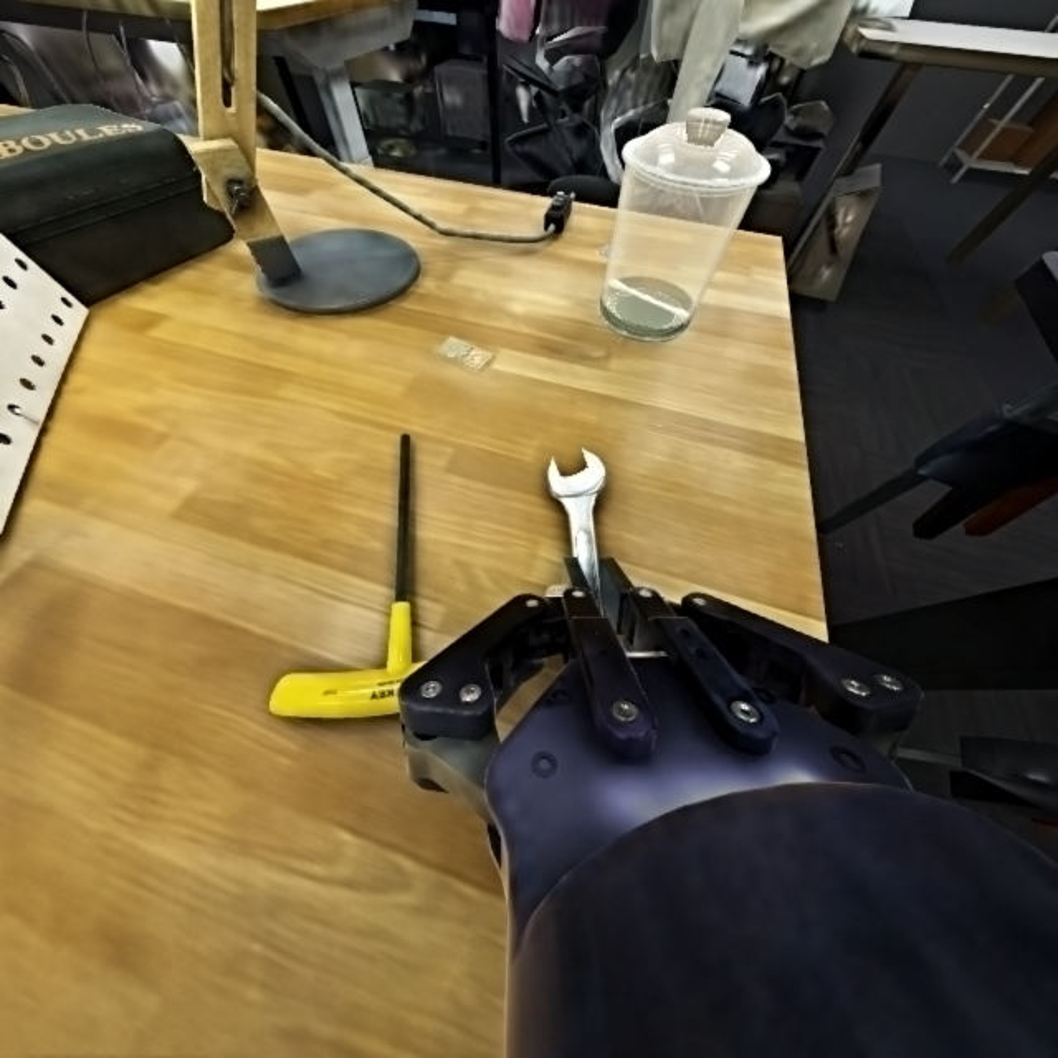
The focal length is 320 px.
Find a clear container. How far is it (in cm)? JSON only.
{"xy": [647, 273], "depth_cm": 23.2}
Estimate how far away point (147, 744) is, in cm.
13.8
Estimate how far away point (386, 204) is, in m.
0.390
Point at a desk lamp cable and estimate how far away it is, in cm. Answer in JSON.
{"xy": [273, 106], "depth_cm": 23.3}
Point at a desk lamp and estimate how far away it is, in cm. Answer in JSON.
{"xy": [371, 266], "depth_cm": 30.5}
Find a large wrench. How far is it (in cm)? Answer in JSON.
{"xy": [581, 518], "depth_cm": 18.2}
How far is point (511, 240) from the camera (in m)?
0.334
